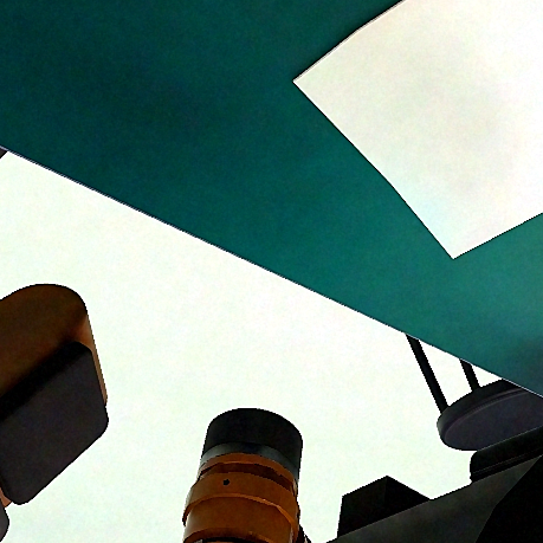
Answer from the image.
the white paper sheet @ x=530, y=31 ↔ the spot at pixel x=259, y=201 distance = 0.14 m
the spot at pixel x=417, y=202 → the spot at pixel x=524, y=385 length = 0.29 m
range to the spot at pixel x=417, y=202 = 0.41 m
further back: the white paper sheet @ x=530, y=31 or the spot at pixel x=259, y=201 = the spot at pixel x=259, y=201
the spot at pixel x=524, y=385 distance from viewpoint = 0.64 m
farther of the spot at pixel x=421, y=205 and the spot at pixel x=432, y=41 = the spot at pixel x=421, y=205
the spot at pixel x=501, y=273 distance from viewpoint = 0.49 m
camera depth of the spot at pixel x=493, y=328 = 0.55 m
